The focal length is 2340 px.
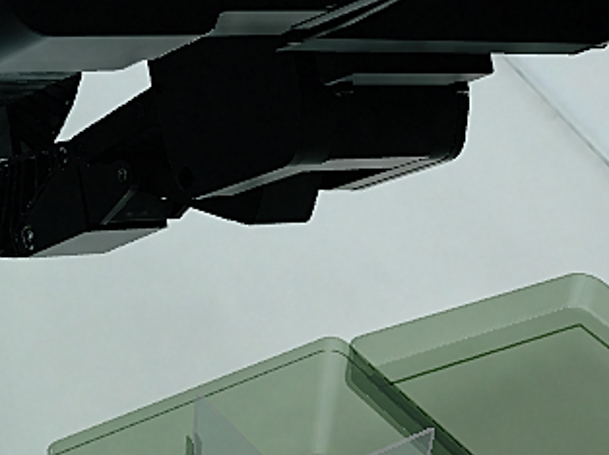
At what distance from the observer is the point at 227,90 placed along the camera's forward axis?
1.702 feet

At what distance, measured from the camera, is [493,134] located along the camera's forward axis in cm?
97.1

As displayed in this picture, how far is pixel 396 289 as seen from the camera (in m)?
0.876

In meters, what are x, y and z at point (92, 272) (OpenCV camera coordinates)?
(-0.078, 0.016, 0.867)

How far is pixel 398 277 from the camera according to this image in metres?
0.882

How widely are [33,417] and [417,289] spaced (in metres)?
0.162

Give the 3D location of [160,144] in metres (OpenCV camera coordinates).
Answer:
(-0.036, -0.021, 0.584)

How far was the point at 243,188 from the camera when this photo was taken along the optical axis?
52.9 cm

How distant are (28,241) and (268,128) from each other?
11.1cm

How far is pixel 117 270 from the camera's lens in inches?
34.22

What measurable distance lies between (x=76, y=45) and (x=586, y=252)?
0.508 metres

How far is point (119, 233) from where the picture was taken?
1.938 feet

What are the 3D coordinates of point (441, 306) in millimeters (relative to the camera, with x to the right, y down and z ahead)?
(51, 29, 870)

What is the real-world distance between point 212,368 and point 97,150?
0.861ft

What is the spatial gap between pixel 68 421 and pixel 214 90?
0.297m

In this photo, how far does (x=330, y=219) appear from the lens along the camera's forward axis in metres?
0.909

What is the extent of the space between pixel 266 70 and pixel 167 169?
62 mm

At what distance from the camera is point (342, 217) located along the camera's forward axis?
0.911 meters
